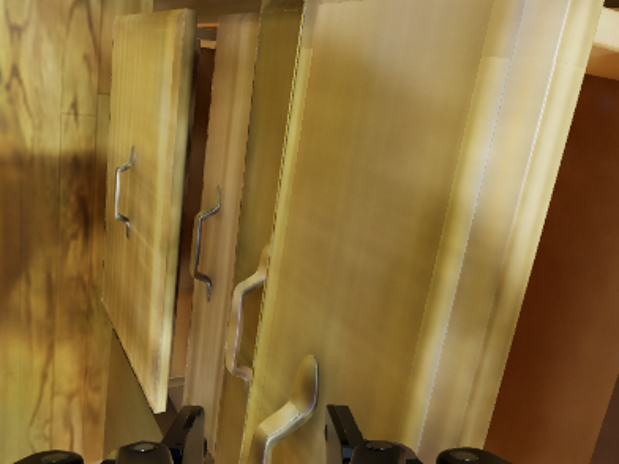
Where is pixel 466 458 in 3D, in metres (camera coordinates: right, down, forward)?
(0.033, 0.048, 0.116)

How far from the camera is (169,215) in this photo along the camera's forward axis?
0.562 metres

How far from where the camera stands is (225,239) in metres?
0.520

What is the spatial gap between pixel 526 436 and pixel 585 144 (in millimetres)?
233

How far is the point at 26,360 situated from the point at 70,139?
411mm

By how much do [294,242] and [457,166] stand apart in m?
0.095

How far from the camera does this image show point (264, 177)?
37.1cm

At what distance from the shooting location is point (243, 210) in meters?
0.402

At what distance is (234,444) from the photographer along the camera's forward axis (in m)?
0.437

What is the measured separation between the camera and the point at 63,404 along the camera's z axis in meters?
0.995

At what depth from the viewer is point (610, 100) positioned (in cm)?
35.0

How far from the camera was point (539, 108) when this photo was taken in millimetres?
140

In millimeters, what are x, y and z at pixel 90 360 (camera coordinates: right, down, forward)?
(-422, 247, 995)

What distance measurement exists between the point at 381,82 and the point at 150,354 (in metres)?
0.530

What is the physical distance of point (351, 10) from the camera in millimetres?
196

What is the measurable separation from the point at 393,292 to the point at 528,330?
0.796 ft

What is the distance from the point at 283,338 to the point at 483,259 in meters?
0.118

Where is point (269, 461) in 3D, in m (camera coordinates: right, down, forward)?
(-0.017, 0.094, 0.220)

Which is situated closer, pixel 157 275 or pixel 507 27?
pixel 507 27

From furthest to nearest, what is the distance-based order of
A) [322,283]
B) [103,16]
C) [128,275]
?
[103,16] → [128,275] → [322,283]

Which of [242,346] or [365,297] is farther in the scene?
[242,346]

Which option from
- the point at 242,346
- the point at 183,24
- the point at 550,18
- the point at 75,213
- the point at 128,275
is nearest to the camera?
the point at 550,18

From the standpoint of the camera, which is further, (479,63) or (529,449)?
(529,449)
